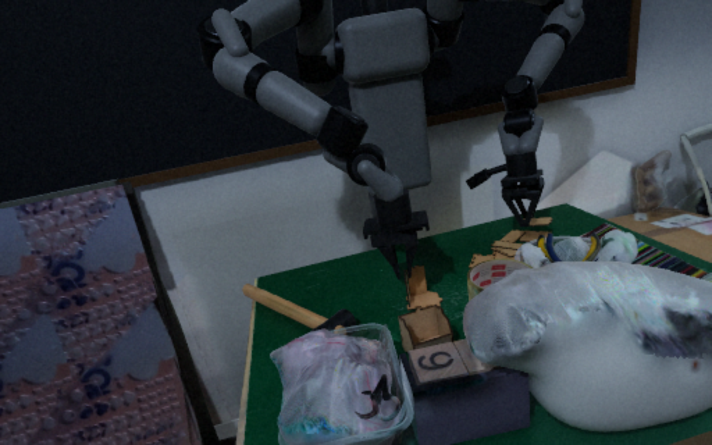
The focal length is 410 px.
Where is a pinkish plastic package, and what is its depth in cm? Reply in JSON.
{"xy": [323, 363], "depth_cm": 44.8}
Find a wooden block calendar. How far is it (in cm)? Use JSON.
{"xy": [481, 392], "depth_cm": 41.5}
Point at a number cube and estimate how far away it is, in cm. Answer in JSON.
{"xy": [442, 362], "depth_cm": 43.8}
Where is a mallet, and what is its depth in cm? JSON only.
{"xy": [299, 314], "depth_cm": 67.5}
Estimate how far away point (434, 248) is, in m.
0.877
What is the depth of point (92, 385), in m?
1.238
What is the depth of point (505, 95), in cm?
80.7
